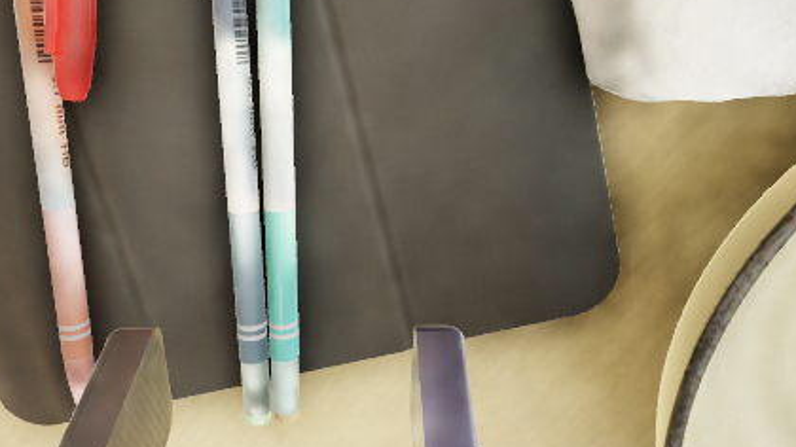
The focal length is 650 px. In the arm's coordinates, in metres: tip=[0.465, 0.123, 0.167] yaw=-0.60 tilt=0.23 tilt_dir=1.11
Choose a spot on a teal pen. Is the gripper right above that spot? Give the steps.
Teal pen: pixel (279, 300)
Where the gripper would land: (322, 222)
Gap right in the image ≈ -0.012 m
Gap up in the image ≈ -0.020 m
Image right, in the arm's axes = (cos(yaw), sin(yaw)) = (cos(-0.60), sin(-0.60)) = (0.825, -0.565)
Image up, in the arm's axes = (-sin(yaw), cos(yaw)) = (0.565, 0.825)
Move = gap right * image right + gap up * image up = -0.012 * (0.825, -0.565) + (-0.020) * (0.565, 0.825) = (-0.021, -0.010) m
New position = tip + move = (0.465, 0.123) + (-0.021, -0.010) = (0.444, 0.113) m
Length of the move = sqrt((-0.021)^2 + (-0.010)^2) = 0.023 m
Lined up (within 0.02 m)? 0.023 >= 0.02, so no
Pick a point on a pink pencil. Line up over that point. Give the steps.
Pink pencil: pixel (67, 237)
Where the gripper would land: (322, 222)
Gap right in the image ≈ -0.070 m
Gap up in the image ≈ -0.003 m
Image right, in the arm's axes = (cos(yaw), sin(yaw)) = (cos(-0.60), sin(-0.60)) = (0.825, -0.565)
Image up, in the arm's axes = (-sin(yaw), cos(yaw)) = (0.565, 0.825)
Move = gap right * image right + gap up * image up = -0.070 * (0.825, -0.565) + (-0.003) * (0.565, 0.825) = (-0.059, 0.037) m
New position = tip + move = (0.465, 0.123) + (-0.059, 0.037) = (0.406, 0.160) m
Length of the move = sqrt((-0.059)^2 + 0.037^2) = 0.070 m
Lined up before moving (within 0.02 m)? 0.070 >= 0.02, so no
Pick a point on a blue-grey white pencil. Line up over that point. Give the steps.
Blue-grey white pencil: pixel (245, 224)
Where the gripper would land: (322, 222)
Gap right in the image ≈ -0.020 m
Gap up in the image ≈ 0.002 m
Image right, in the arm's axes = (cos(yaw), sin(yaw)) = (cos(-0.60), sin(-0.60)) = (0.825, -0.565)
Image up, in the arm's axes = (-sin(yaw), cos(yaw)) = (0.565, 0.825)
Move = gap right * image right + gap up * image up = -0.020 * (0.825, -0.565) + 0.002 * (0.565, 0.825) = (-0.015, 0.013) m
New position = tip + move = (0.465, 0.123) + (-0.015, 0.013) = (0.450, 0.136) m
Length of the move = sqrt((-0.015)^2 + 0.013^2) = 0.01985 m
Lined up before moving (within 0.02 m)? 0.01985 < 0.02, so yes
